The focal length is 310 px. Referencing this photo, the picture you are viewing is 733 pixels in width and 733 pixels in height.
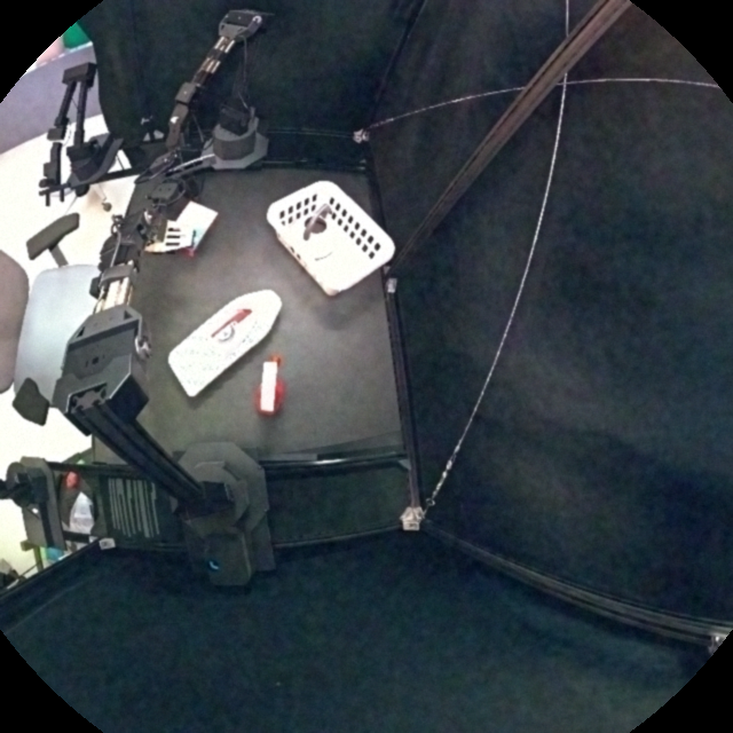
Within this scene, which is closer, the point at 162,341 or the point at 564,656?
the point at 564,656

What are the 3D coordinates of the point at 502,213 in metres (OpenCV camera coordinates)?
(0.193, -0.218, 0.377)

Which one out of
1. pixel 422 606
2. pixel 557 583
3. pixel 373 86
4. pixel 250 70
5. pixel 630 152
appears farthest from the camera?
pixel 373 86

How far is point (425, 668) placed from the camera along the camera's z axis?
193mm

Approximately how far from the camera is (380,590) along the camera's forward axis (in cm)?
37.3

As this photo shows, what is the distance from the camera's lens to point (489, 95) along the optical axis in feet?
1.093

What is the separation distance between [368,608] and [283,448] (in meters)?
0.382

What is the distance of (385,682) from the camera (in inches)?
7.31

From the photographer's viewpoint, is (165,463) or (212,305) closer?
(165,463)

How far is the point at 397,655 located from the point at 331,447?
0.469 meters

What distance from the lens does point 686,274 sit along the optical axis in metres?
0.153

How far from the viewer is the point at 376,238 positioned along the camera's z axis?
2.312 feet

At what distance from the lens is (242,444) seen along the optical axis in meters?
0.608

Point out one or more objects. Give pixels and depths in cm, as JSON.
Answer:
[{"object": "white basket", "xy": [340, 265], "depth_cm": 75.6}, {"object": "white patterned board", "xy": [195, 373], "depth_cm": 57.7}]

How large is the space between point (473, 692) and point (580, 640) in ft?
0.408

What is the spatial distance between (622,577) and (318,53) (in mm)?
1221

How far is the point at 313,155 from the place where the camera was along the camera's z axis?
82.7 centimetres

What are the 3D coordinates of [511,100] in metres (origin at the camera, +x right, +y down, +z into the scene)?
(0.209, -0.385, 0.297)
